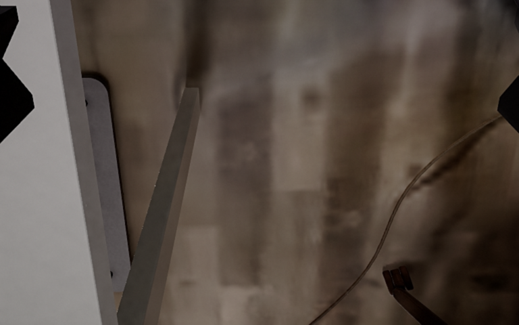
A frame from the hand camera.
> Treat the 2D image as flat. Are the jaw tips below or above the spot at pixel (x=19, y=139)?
Above
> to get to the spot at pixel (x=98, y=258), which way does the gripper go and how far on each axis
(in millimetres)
left by 76, down by 126, forward by 90
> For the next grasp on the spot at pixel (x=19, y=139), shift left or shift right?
left
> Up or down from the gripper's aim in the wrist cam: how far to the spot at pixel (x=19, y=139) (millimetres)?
down by 63
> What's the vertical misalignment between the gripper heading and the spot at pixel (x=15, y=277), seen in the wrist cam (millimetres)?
down by 129
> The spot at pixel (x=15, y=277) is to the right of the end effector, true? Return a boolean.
False
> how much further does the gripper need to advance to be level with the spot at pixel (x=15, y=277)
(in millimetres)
80
